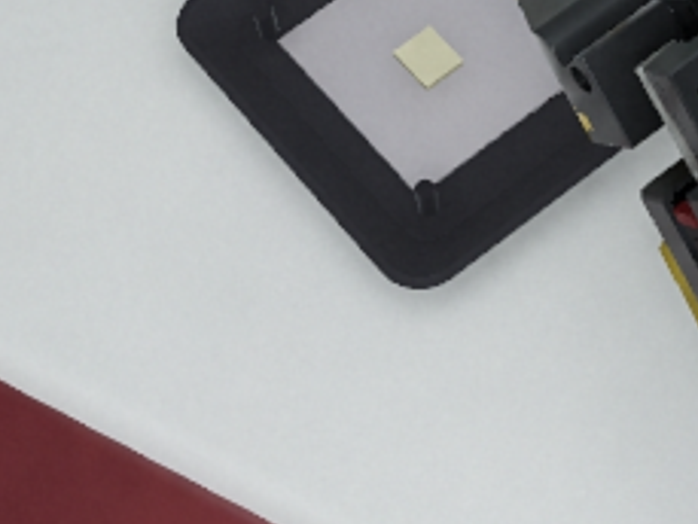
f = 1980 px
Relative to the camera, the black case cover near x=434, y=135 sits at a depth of 0.50 m.
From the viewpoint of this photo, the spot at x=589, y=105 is 0.36 m away.
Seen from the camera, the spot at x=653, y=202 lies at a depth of 0.35 m.
